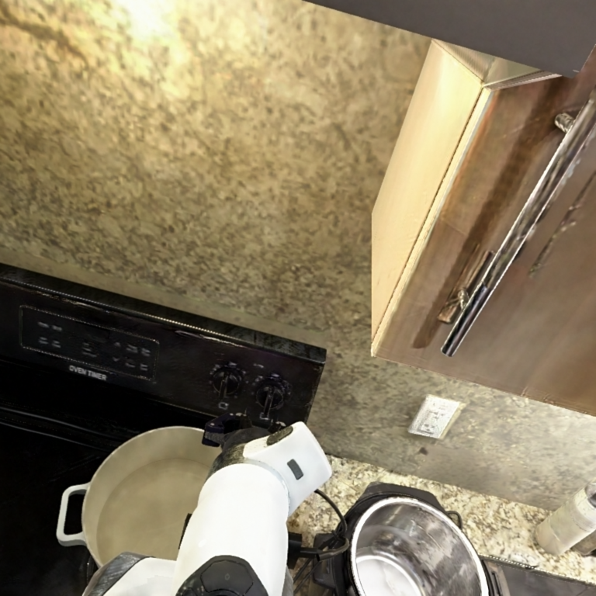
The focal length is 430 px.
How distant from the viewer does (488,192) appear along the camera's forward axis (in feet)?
0.91

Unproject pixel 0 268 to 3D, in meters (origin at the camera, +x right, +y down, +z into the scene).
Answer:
(-0.485, -0.049, 0.700)

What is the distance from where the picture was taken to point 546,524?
89.0 cm

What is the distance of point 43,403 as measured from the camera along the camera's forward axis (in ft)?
2.73

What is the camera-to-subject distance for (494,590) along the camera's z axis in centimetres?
62.9

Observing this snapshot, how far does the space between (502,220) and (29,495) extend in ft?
2.68

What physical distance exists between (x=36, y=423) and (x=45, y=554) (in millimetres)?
243

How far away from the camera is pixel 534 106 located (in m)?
0.25

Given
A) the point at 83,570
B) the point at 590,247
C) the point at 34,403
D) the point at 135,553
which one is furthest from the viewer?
the point at 34,403

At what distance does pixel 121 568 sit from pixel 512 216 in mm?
419

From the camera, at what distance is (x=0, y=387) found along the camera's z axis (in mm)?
836

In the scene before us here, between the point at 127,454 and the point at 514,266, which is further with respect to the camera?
the point at 127,454

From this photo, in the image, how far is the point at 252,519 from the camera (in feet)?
1.10

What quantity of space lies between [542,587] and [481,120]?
3.433 feet

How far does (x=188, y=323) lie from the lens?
0.70 m

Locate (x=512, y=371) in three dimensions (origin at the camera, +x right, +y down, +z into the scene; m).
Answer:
(0.181, 0.062, 0.362)

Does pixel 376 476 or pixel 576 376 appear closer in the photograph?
pixel 576 376
